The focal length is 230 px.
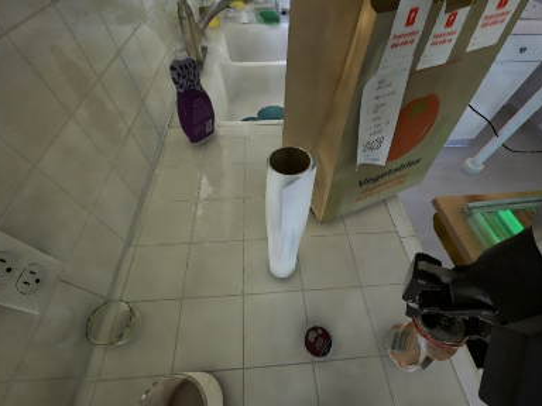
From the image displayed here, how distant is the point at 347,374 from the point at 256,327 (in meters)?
0.160

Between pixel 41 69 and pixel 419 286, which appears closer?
pixel 419 286

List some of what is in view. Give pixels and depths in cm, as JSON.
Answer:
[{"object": "drawer", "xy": [511, 44], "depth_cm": 135.9}, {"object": "coffee pod", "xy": [312, 343], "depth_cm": 34.5}, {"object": "paper towel roll", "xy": [292, 195], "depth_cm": 23.6}, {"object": "purple dish soap bottle", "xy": [188, 76], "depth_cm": 53.1}, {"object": "clear round container", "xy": [99, 327], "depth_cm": 38.1}]

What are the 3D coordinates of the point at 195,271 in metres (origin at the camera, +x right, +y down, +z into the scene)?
(-0.146, 0.135, 0.456)

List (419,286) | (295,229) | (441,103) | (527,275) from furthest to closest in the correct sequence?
(441,103), (295,229), (419,286), (527,275)

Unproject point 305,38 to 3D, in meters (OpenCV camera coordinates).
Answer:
(0.054, -0.255, 0.361)

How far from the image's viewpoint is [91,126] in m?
0.407

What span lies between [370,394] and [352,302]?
13.0cm

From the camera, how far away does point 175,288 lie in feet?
1.437

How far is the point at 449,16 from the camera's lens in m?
0.275

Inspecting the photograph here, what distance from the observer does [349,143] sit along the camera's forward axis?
1.137 ft

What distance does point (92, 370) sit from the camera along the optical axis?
367 mm

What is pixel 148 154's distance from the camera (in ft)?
1.989

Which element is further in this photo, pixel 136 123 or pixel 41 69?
pixel 136 123

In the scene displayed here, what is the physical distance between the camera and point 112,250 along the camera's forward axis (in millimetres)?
446

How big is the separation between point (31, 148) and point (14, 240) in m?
0.115

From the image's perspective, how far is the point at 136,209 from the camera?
0.535 meters

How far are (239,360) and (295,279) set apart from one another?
0.525ft
